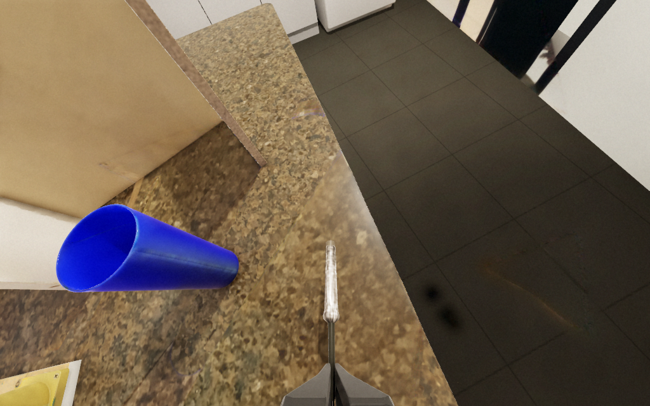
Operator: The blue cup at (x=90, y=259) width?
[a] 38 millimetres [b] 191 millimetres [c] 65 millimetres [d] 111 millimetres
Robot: [c] 65 millimetres
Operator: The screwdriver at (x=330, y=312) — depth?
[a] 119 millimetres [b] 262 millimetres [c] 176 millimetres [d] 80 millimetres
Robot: [c] 176 millimetres
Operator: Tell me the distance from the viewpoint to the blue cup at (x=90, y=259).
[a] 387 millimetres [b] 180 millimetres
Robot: [b] 180 millimetres
